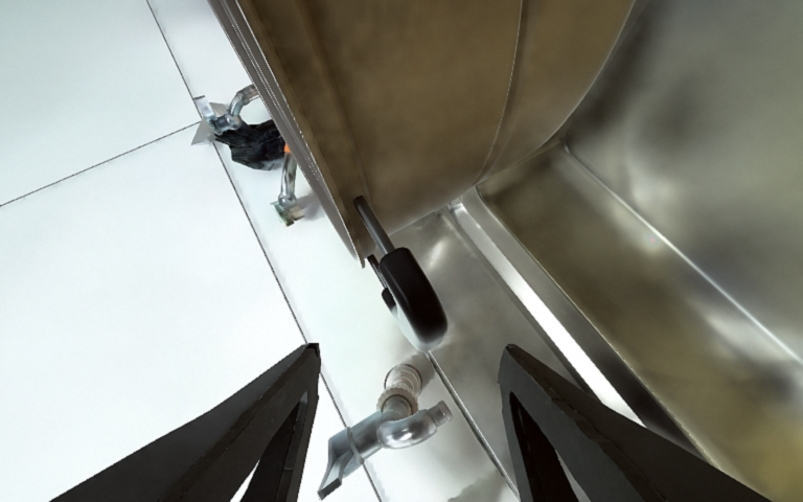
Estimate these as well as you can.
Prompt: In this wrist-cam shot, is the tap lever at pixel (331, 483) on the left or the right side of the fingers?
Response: From what I can see, left.

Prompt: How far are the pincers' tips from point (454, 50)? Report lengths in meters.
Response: That's about 0.094 meters.

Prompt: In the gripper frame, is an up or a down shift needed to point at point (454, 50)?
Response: Shift up.

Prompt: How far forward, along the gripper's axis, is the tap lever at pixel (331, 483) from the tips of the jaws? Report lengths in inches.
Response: Still 0.9 inches.

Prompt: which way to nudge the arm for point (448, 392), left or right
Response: I'd say right.

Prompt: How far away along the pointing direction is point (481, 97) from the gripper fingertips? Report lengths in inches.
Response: Roughly 1.7 inches ahead of the tips.

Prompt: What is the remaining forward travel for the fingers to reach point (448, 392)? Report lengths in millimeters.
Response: Approx. 199 millimeters.

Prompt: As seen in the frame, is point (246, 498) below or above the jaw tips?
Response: In the frame, point (246, 498) is below the jaw tips.

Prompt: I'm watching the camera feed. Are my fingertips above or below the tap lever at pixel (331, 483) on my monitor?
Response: The fingertips appear above the tap lever at pixel (331, 483) in the camera image.

